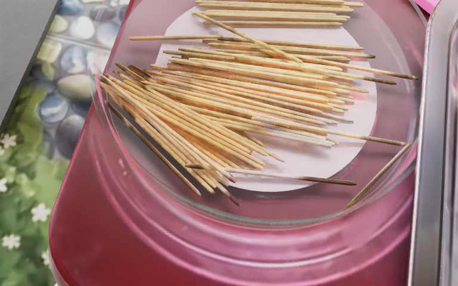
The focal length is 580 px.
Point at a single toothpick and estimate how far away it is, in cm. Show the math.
Location: (333, 72)
Edge pixels: (235, 56), (397, 83)
Span in the image = sqrt((397 - 235)**2 + (83 - 56)**2) = 164 px
True span ~ 7.1 cm
Distance = focal length * true span / span in the image = 580 * 7.1 / 164 = 25.1 cm
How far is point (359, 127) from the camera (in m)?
0.246
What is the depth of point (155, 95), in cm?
23.6
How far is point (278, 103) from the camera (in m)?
0.244
